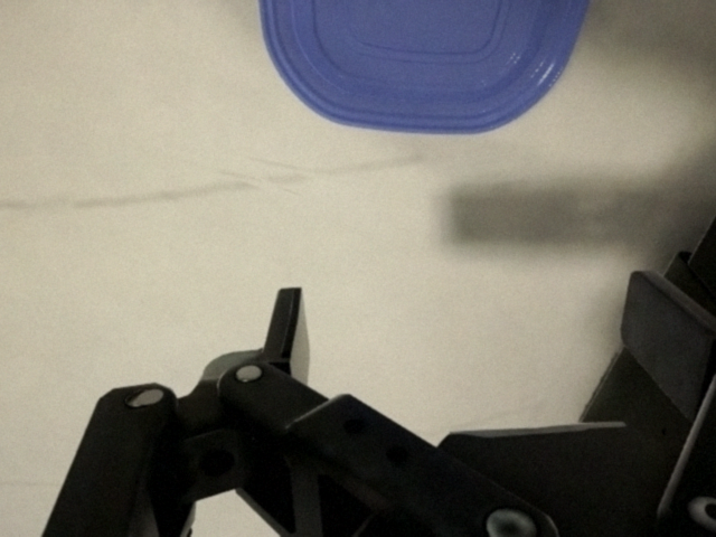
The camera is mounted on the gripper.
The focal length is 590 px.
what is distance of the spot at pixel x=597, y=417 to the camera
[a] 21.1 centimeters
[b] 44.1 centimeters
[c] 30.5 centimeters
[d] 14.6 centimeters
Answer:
c
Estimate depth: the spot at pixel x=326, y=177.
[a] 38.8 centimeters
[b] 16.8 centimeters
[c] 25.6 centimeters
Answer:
c
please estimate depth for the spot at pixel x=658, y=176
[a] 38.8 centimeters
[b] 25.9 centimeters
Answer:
b
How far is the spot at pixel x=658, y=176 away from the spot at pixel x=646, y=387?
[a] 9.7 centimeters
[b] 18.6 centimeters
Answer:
a
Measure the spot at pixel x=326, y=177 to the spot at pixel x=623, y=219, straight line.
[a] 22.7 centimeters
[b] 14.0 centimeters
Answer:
b
